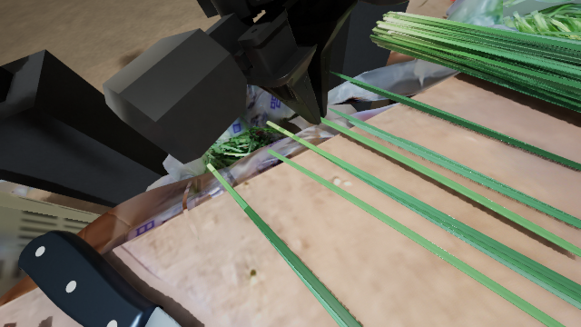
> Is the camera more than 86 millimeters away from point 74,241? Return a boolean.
True
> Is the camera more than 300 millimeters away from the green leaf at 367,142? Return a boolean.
False
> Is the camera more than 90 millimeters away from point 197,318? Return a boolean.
True
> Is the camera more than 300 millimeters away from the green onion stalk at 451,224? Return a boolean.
False
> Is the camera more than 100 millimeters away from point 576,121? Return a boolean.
True
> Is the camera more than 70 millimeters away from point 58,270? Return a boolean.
True
